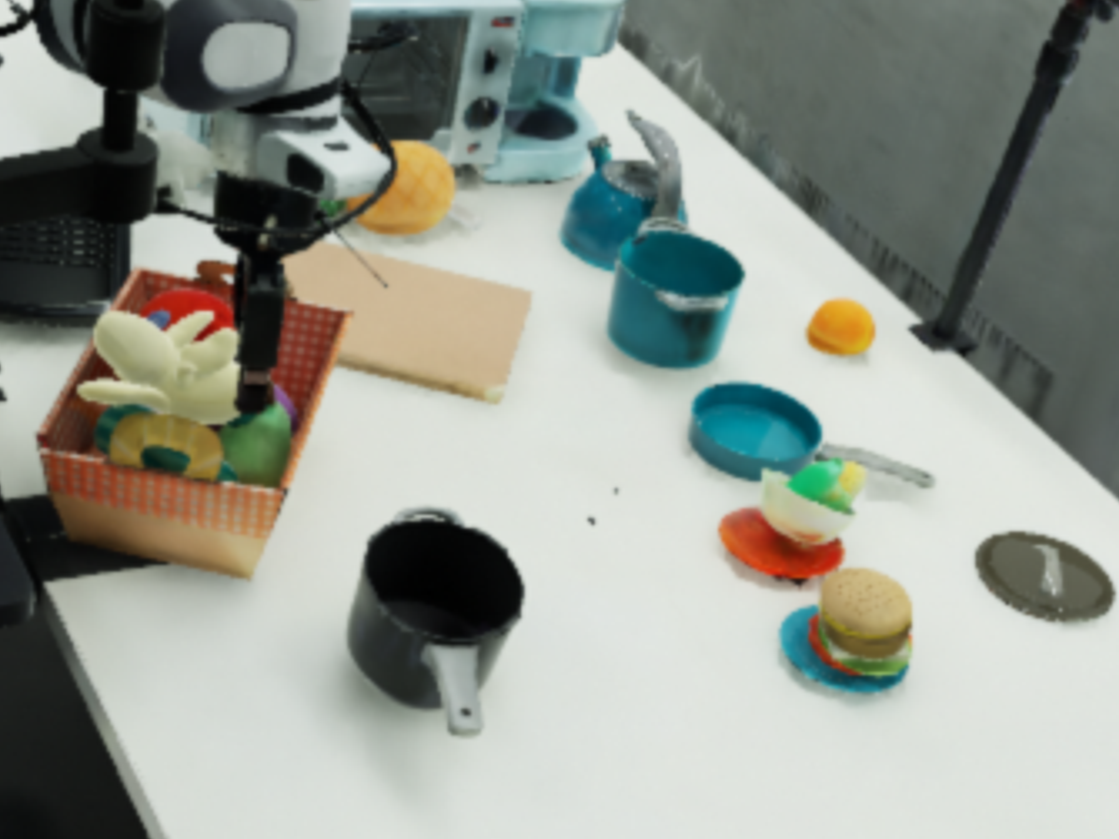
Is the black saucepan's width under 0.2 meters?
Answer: Yes
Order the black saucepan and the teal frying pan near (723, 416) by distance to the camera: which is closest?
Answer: black saucepan
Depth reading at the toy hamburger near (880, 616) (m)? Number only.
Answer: 1.55
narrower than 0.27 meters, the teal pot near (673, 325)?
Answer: Yes
